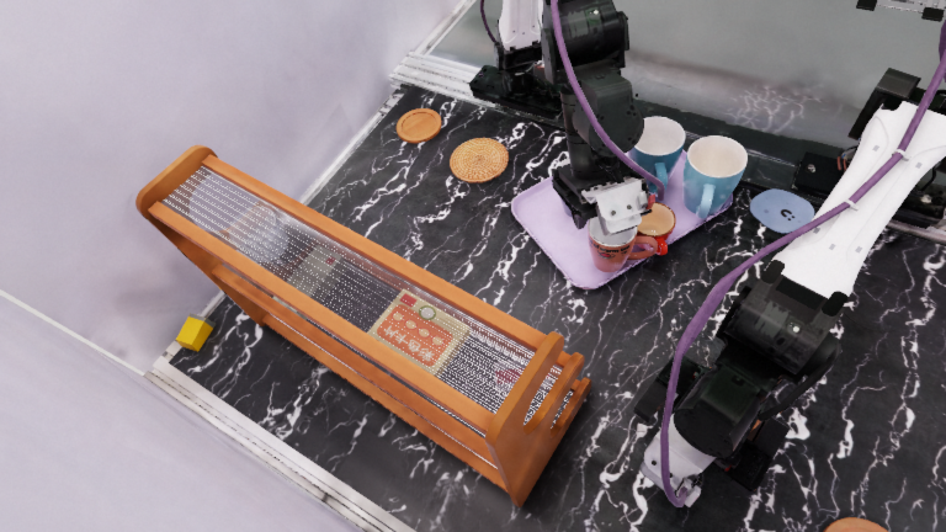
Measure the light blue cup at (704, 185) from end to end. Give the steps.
Actual size ≈ 12.2 cm
Endpoints: (693, 212), (726, 136)
Size in the image = √((726 - 693)² + (212 - 136)²) = 83 px
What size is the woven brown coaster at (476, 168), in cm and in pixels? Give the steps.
Actual size ≈ 10.9 cm
Endpoints: (449, 160), (508, 160)
Size in the image = 508 - 449 = 59 px
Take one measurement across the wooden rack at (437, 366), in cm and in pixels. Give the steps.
Actual size ≈ 57.1 cm
Endpoints: (171, 162), (562, 436)
Size in the image = √((562 - 171)² + (436 - 162)²) = 477 px
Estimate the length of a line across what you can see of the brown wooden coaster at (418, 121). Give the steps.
Actual size ≈ 8.9 cm
Endpoints: (396, 125), (440, 125)
Size in the image = 440 - 396 = 44 px
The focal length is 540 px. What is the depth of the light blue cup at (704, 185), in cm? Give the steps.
Depth = focal length · actual size / size in the image = 540 · 12.2 / 83 = 79.4 cm
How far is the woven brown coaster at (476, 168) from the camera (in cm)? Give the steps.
Depth = focal length · actual size / size in the image = 540 · 10.9 / 59 = 99.8 cm
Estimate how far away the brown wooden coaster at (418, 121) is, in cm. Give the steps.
Depth = focal length · actual size / size in the image = 540 · 8.9 / 44 = 109.2 cm
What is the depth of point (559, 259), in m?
0.859
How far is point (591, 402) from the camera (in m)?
0.735
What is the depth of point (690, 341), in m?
0.455
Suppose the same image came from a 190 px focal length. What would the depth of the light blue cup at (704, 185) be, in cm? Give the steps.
Depth = focal length · actual size / size in the image = 190 · 12.2 / 83 = 27.9 cm
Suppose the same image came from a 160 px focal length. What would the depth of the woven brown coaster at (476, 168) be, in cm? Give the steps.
Depth = focal length · actual size / size in the image = 160 · 10.9 / 59 = 29.6 cm
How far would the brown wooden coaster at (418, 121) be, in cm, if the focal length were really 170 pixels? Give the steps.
Depth = focal length · actual size / size in the image = 170 · 8.9 / 44 = 34.4 cm
